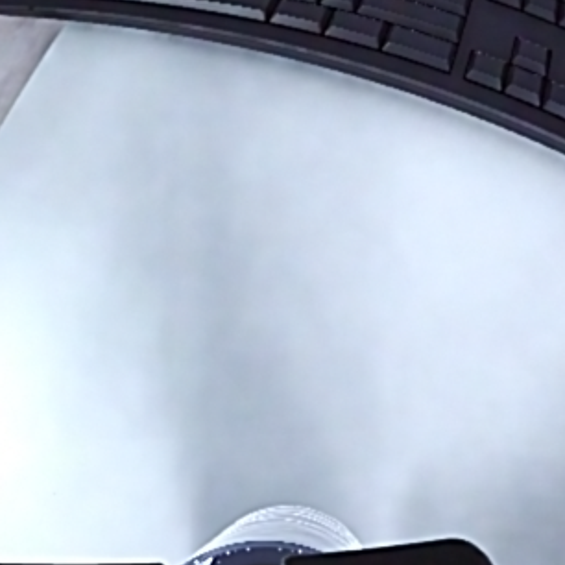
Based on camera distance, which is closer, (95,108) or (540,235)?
(540,235)

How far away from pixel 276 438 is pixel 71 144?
178 mm

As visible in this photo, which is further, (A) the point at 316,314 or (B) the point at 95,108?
(B) the point at 95,108

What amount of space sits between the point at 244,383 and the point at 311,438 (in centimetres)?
3.6

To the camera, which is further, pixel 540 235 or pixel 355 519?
pixel 540 235

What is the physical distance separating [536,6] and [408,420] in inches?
8.33

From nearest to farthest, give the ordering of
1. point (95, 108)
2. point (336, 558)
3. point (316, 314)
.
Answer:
point (336, 558) → point (316, 314) → point (95, 108)

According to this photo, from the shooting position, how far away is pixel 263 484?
22.6cm

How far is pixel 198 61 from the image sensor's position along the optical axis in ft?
0.930

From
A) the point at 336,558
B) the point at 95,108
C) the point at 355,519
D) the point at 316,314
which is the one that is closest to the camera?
the point at 336,558

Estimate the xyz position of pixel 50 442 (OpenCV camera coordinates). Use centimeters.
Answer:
(-10.4, 7.1, 23.6)

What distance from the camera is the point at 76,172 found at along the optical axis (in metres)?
0.272

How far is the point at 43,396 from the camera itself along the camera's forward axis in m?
0.242

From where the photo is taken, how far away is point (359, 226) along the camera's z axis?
0.830 feet

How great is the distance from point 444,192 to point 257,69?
109 millimetres

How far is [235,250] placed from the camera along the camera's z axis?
0.254 m

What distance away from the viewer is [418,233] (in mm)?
250

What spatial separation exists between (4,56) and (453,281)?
341mm

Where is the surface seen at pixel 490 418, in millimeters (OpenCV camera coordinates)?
(89, 53, 227)

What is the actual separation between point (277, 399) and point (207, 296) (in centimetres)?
5.4

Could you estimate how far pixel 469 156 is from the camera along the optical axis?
25.9 centimetres

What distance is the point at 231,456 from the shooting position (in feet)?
0.755

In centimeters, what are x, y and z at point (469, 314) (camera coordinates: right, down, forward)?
(8.1, 1.2, 23.9)
